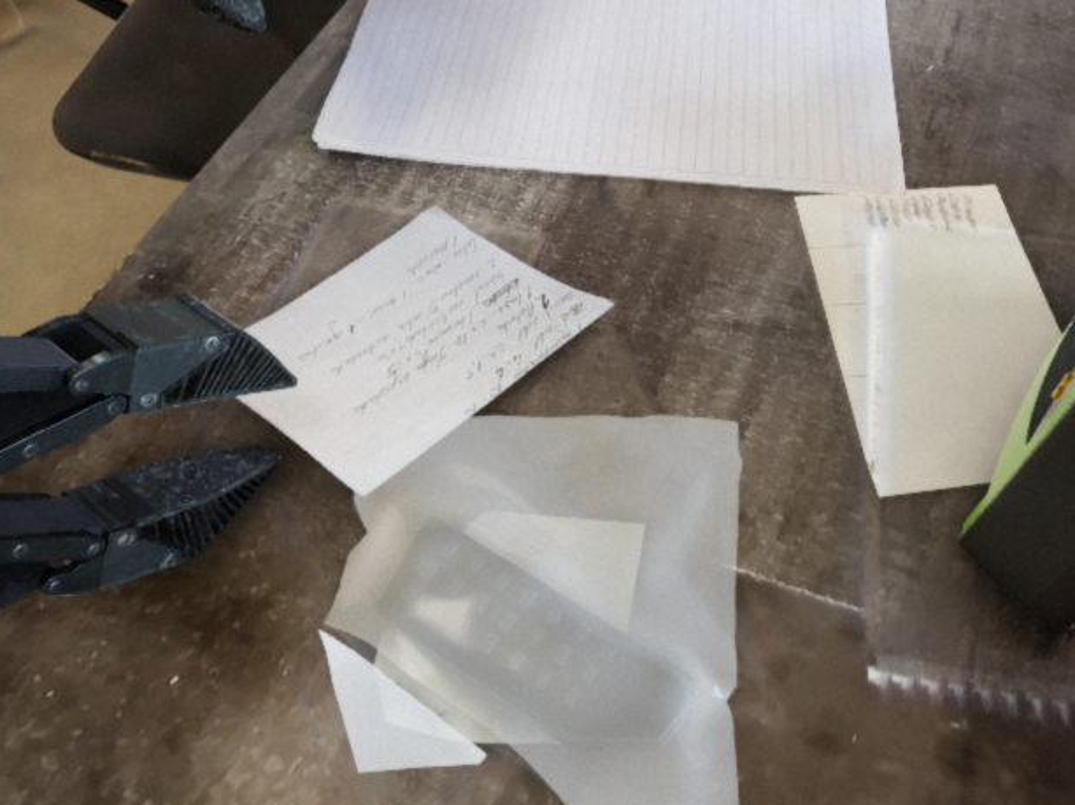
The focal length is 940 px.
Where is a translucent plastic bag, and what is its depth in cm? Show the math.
Position in the image: (602, 688)
Opposite edges: (322, 642), (734, 642)
Size in the image = 734 − 322 = 412 px
True size ≈ 14.3 cm
Distance = focal length × true size / size in the image = 940 × 14.3 / 412 = 32.6 cm
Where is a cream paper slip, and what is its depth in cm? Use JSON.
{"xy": [951, 320], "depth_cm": 41.3}
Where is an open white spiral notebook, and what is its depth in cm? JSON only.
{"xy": [479, 9], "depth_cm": 54.1}
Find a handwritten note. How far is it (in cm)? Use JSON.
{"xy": [502, 316], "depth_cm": 41.3}
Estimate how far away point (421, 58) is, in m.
0.516
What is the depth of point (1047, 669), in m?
0.329
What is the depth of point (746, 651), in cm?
33.3
